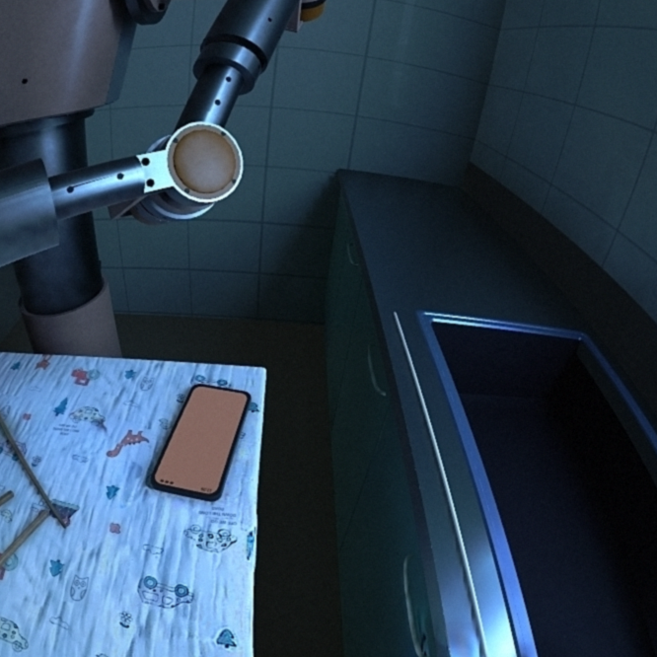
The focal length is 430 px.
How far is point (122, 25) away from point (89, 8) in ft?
0.288

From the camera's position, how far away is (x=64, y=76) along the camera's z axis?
402 millimetres

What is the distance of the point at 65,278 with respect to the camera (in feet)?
1.972

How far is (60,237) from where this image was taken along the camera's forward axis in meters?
0.564

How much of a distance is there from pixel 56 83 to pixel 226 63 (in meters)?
0.272

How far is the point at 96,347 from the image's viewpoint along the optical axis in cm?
69.5

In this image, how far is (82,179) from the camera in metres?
0.227

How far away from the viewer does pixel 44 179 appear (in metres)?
0.202

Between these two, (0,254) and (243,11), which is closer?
(0,254)

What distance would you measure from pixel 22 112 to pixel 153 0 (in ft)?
0.717

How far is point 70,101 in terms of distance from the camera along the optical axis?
0.429m

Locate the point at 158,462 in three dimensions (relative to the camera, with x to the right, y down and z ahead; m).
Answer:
(-0.186, 0.141, 0.423)

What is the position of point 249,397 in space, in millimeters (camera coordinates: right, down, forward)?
(-100, 85, 526)

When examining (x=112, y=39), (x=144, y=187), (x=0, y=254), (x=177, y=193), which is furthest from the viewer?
(x=112, y=39)

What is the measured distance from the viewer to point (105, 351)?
72.0cm

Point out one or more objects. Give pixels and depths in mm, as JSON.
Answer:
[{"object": "smartphone", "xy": [205, 447], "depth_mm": 451}]

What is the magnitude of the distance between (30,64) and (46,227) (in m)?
0.378

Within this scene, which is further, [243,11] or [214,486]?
[214,486]
